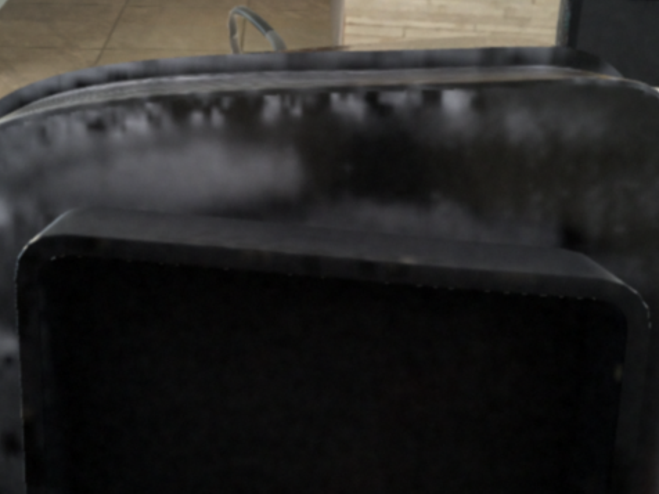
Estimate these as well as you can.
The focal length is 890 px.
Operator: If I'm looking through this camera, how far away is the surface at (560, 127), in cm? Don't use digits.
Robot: Ten centimetres.
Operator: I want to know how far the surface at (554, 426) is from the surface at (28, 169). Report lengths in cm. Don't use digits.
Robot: Seven centimetres.
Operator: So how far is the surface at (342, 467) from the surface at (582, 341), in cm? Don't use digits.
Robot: Three centimetres.
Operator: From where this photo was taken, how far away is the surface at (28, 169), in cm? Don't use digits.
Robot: Ten centimetres.
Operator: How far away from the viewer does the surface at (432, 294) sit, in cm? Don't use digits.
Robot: Ten centimetres.
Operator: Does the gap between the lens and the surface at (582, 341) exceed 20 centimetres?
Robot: No.
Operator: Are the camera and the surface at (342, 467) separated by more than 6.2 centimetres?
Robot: Yes.
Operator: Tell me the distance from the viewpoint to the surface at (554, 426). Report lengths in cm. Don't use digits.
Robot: Ten centimetres.
